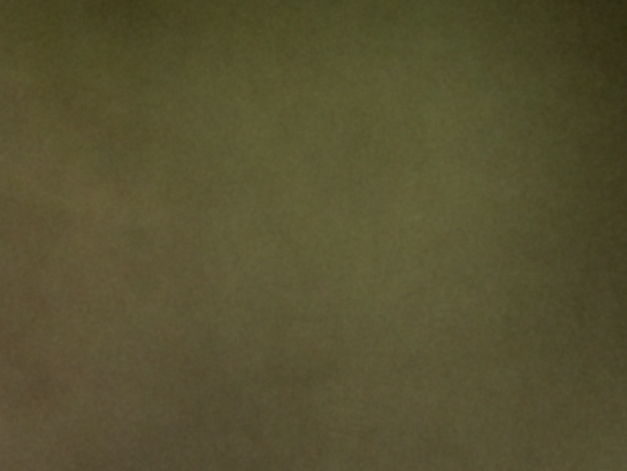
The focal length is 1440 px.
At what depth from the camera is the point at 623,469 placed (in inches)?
2.36

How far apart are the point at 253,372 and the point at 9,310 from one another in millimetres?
10

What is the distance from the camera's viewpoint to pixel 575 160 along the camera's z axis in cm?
5.1

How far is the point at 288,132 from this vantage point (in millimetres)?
51

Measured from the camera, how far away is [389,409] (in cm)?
5.7

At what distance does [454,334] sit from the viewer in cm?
5.5

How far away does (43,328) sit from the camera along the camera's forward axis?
0.06 metres

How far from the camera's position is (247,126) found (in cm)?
5.1

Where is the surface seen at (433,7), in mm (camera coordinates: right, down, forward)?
(4, -8, 48)

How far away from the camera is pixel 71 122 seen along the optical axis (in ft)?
0.17

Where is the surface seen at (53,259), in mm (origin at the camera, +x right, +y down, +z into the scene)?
(-10, 1, 56)

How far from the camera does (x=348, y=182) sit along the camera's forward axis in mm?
51

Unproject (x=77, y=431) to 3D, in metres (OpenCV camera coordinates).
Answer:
(-0.010, 0.008, 0.060)
